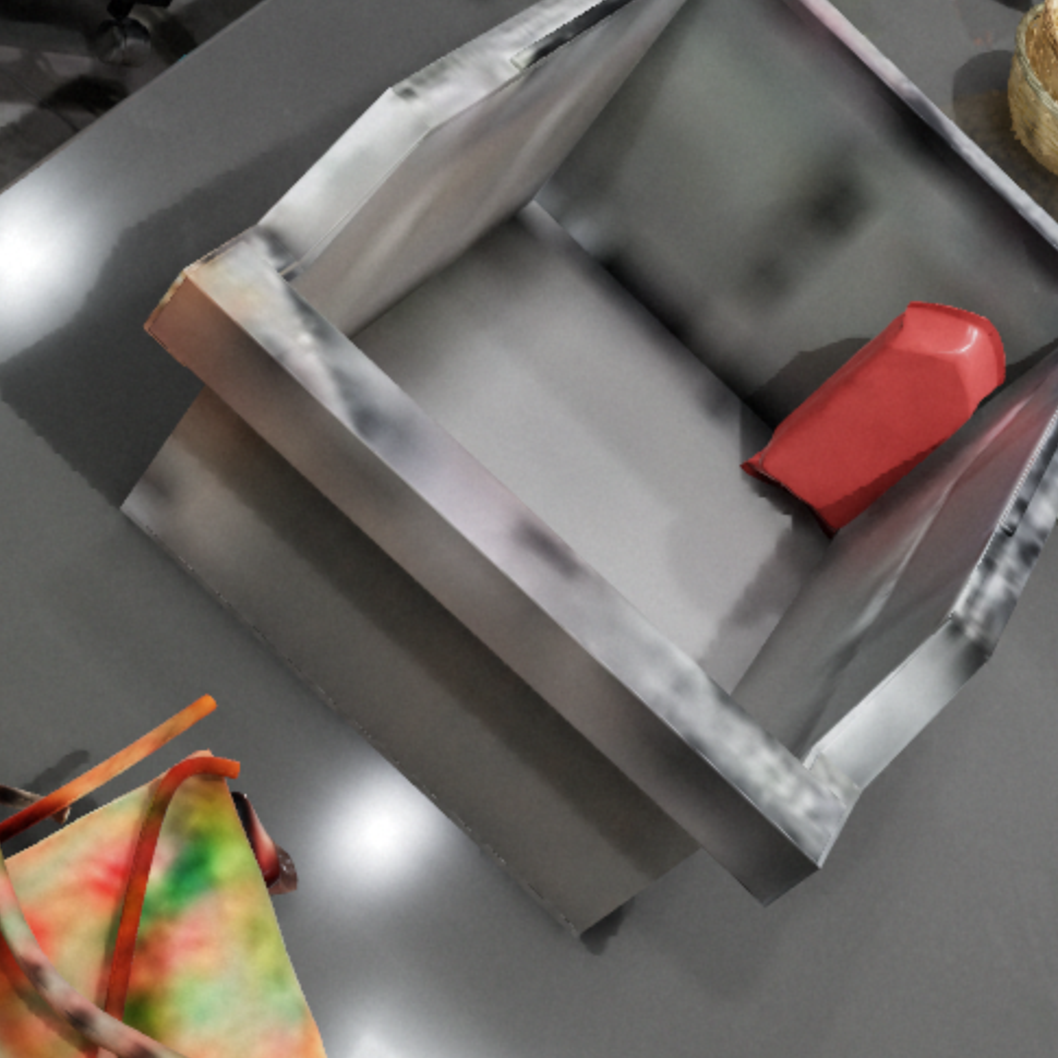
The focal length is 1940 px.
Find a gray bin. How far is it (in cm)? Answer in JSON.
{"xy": [594, 398], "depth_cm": 87.2}
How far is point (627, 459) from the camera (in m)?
0.861
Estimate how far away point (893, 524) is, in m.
0.837
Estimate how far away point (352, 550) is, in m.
0.656
